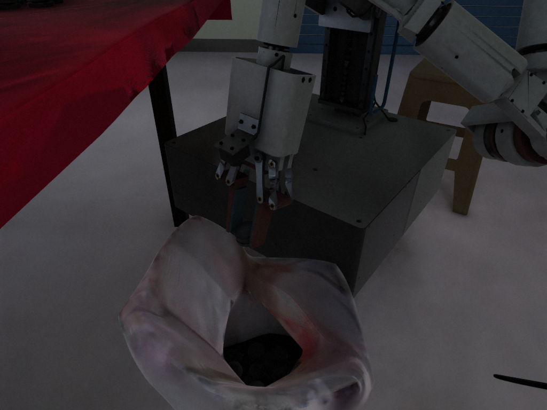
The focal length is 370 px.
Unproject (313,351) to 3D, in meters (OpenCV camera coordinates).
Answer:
(0.060, 0.220, 0.560)

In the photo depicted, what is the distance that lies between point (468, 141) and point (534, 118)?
3.133ft

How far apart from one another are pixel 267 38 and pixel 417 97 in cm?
107.1

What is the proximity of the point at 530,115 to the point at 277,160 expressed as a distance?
265 mm

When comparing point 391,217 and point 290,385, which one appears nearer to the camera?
point 290,385

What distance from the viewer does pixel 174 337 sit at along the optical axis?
1.395 feet

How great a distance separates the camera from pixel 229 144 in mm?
370

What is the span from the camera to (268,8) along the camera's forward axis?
334 millimetres

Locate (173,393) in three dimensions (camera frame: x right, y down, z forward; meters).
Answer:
(-0.108, 0.204, 0.402)

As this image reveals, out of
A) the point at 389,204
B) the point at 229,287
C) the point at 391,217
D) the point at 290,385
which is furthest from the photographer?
the point at 391,217

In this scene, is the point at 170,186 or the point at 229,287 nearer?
the point at 229,287

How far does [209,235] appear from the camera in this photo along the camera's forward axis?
22.51 inches

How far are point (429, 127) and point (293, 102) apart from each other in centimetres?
80.2

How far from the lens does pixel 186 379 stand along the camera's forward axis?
0.376 metres

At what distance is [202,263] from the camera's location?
55.0 cm

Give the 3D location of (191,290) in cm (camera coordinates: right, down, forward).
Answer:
(-11.4, 11.9, 51.7)

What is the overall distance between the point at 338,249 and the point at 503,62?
43.4 cm

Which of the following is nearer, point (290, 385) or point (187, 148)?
point (290, 385)

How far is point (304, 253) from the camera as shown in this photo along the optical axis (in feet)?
2.570

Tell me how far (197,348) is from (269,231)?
397 millimetres

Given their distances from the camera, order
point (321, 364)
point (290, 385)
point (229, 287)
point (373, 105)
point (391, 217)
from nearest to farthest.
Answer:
point (290, 385) → point (321, 364) → point (229, 287) → point (391, 217) → point (373, 105)

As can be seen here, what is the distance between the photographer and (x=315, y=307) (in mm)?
574

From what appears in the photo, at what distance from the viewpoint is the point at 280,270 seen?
654 mm
